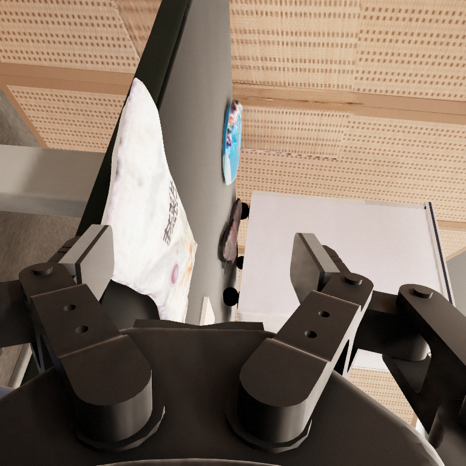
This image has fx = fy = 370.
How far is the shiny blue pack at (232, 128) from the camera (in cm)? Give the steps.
True size ≈ 16.4 cm
Opposite edges: (228, 184), (235, 98)
Size in the image = √((235 - 228)² + (184 - 98)²) = 86 px
Distance from the camera = focal length × true size / size in the image = 370 × 16.4 / 86 = 70.6 cm
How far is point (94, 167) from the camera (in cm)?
48.7
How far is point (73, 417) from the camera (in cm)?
6.1
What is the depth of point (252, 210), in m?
1.090
